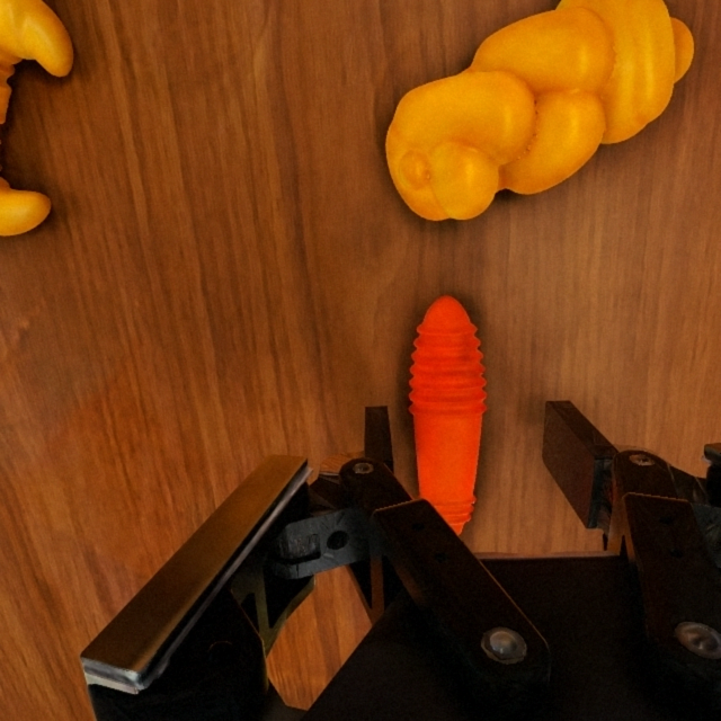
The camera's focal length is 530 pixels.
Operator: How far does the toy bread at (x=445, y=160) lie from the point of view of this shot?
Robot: Approx. 131 mm
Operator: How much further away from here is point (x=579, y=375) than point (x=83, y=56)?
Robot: Approx. 28 mm
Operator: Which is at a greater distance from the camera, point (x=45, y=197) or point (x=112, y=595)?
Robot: Point (x=112, y=595)
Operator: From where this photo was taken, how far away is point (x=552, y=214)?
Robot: Approx. 157 mm
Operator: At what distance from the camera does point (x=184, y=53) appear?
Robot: Approx. 144 mm
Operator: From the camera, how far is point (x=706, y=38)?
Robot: Approx. 142 mm
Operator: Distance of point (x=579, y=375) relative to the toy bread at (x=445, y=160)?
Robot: Approx. 86 mm
